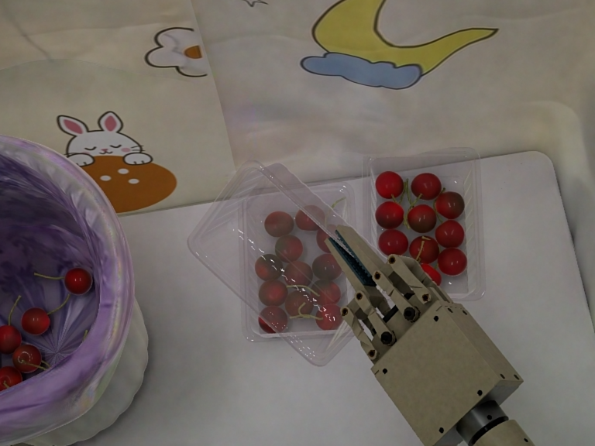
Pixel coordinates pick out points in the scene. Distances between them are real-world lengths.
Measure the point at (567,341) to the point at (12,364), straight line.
59.0 cm

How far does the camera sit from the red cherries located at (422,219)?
120.9 cm

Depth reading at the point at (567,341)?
118.6 cm

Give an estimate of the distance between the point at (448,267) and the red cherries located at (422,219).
5.9 cm

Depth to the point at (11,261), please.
119.0 cm

